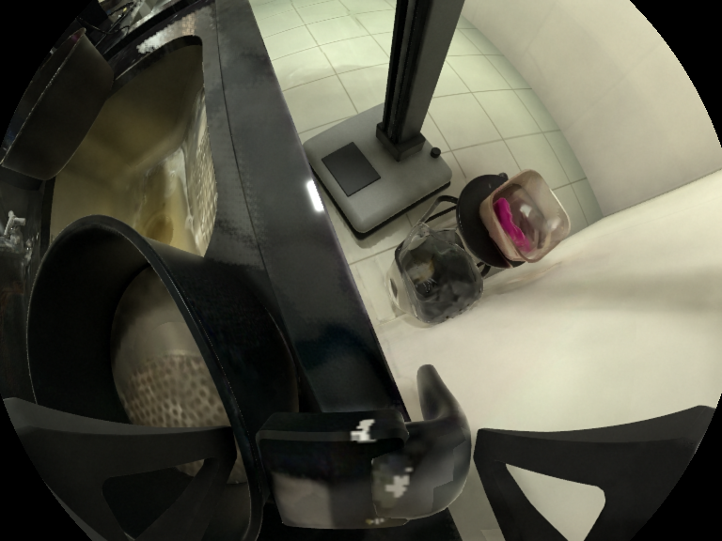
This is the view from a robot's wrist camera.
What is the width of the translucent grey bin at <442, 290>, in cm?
23.6 centimetres
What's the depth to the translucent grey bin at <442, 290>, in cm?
74.2 centimetres
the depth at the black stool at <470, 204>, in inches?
27.1 inches
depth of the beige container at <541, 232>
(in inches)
26.0 inches
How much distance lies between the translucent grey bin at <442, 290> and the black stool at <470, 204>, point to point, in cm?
26.5 centimetres
